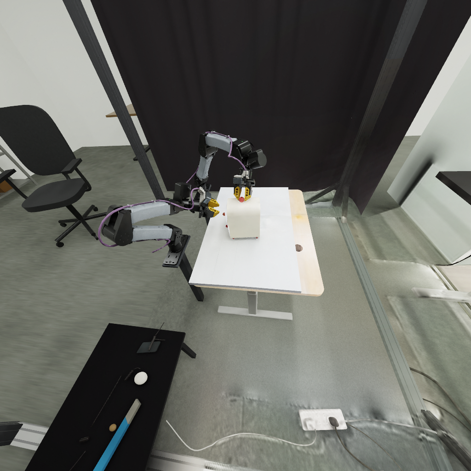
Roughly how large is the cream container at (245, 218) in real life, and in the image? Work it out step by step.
True size ≈ 16.6 cm
Edges: (225, 218), (260, 218)
Size in the image = 260 - 225 = 35 px
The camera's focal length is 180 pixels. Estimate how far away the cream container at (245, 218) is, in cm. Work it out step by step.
Distance = focal length × true size / size in the image = 180 × 16.6 / 35 = 85.4 cm
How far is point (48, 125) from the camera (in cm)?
161.4
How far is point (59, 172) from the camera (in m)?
1.83
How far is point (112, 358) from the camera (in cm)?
85.9
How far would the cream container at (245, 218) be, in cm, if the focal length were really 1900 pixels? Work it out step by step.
Distance = focal length × true size / size in the image = 1900 × 16.6 / 35 = 901.1 cm
